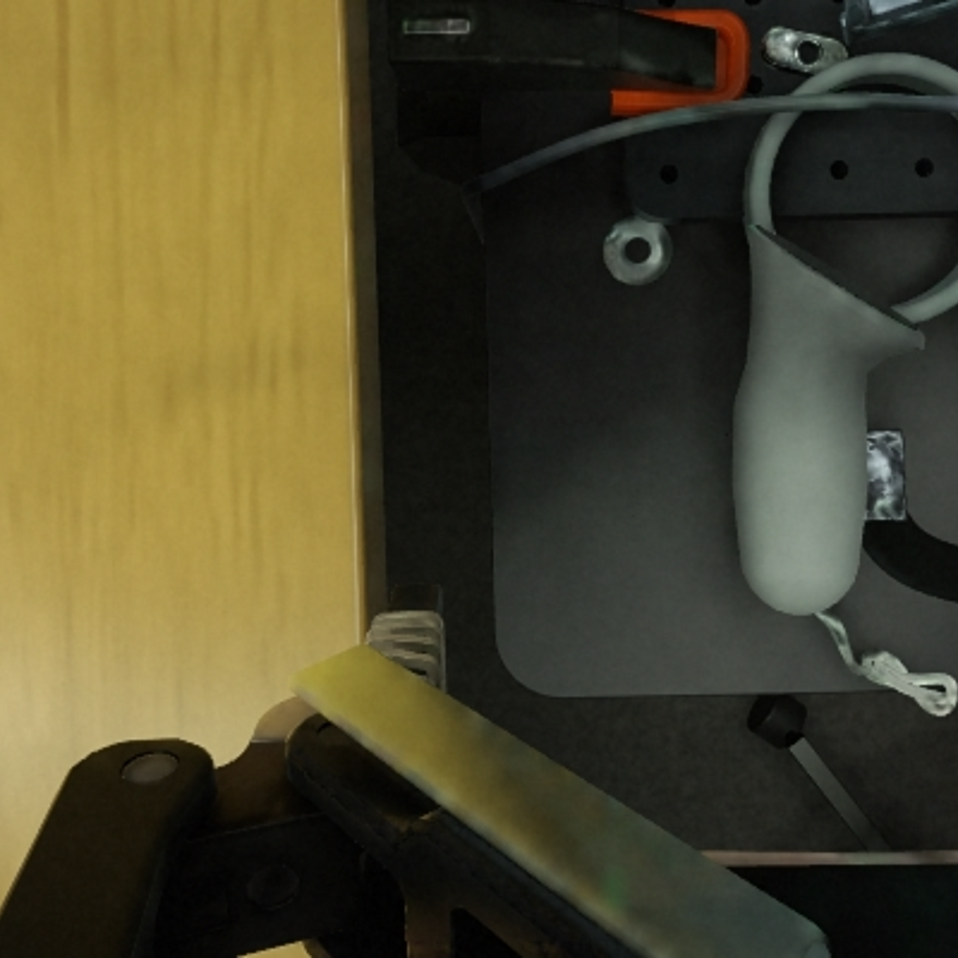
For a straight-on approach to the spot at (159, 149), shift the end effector 96 mm to the left and 70 mm up.
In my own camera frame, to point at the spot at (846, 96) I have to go up.
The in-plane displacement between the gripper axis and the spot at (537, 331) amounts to 25 mm to the left and 13 mm up.
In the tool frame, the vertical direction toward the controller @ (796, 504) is down.
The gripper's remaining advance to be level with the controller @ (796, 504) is 120 mm.
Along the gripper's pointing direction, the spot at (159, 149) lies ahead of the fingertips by 46 mm.
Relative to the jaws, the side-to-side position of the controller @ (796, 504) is 46 mm to the right.
